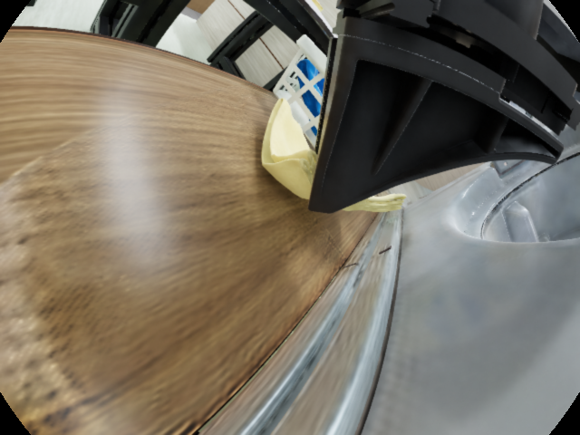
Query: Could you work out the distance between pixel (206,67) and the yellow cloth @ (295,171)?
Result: 10.6 centimetres
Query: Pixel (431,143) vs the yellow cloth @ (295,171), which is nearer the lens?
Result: pixel (431,143)
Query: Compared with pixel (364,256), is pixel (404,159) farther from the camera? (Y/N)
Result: N
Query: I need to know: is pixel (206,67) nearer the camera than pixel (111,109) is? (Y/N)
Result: N
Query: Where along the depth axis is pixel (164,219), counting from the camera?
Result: 7.0 centimetres
